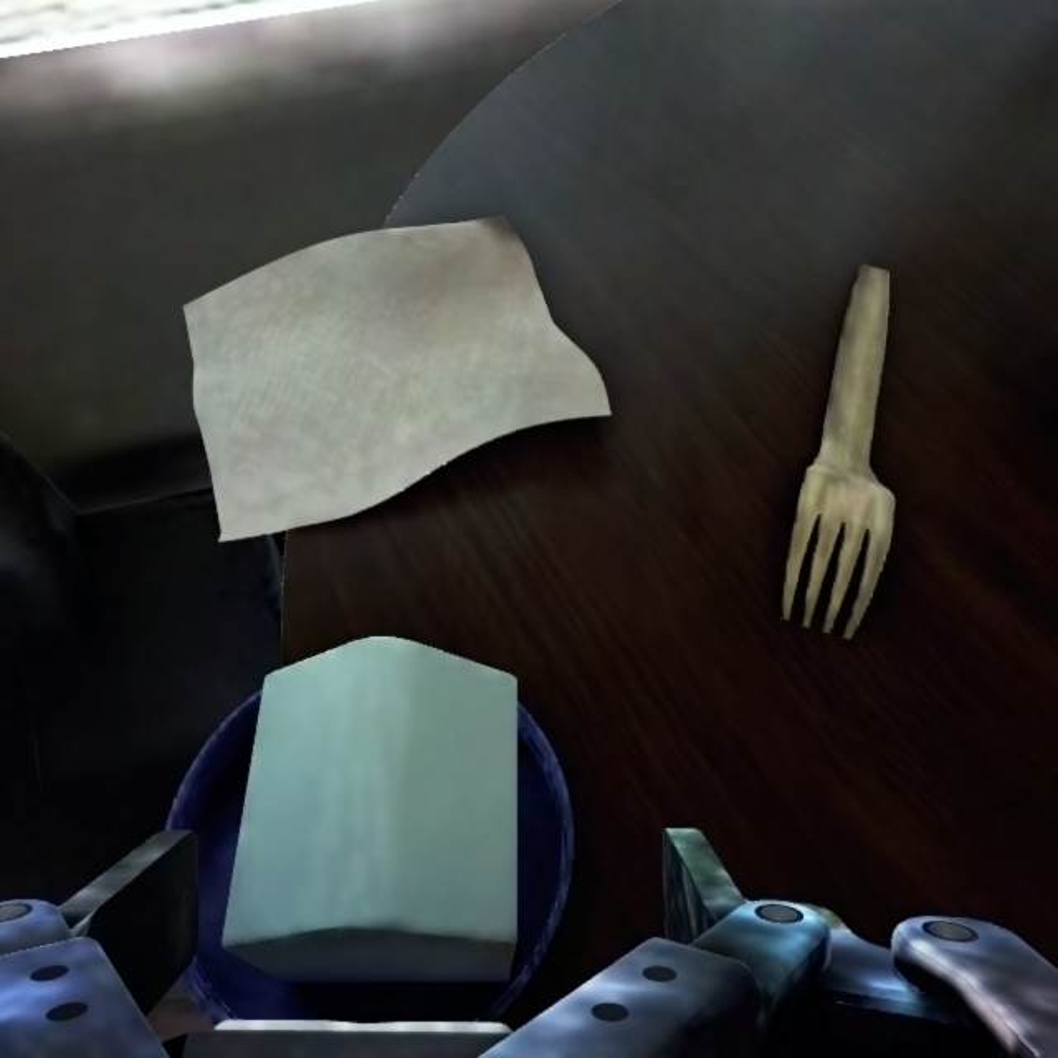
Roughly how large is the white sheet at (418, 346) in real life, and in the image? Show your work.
Actual size ≈ 12.2 cm
Opposite edges: (200, 431), (543, 299)
Size in the image = √((543 − 200)² + (431 − 299)²) = 368 px
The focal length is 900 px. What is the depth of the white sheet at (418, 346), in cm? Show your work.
Depth = focal length × actual size ÷ size in the image = 900 × 12.2 ÷ 368 = 29.8 cm
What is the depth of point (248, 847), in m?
0.160
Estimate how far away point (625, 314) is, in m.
0.316
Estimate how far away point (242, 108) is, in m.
0.794
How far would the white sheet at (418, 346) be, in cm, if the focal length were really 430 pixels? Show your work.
Depth = focal length × actual size ÷ size in the image = 430 × 12.2 ÷ 368 = 14.3 cm
